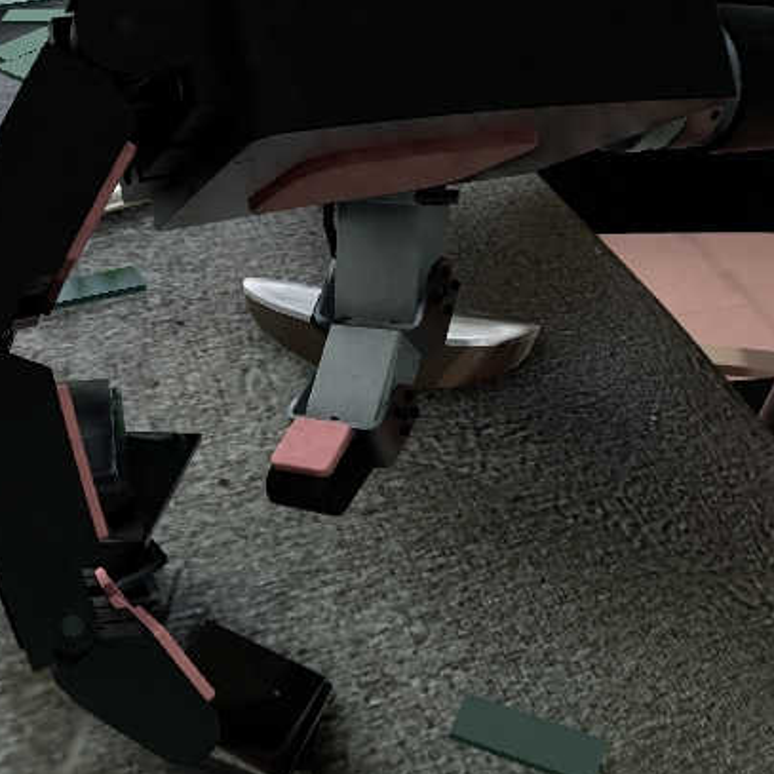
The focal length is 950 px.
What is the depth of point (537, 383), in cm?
51.8
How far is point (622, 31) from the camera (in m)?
0.211
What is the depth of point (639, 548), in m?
0.446
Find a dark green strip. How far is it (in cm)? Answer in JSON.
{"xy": [556, 752], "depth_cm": 35.3}
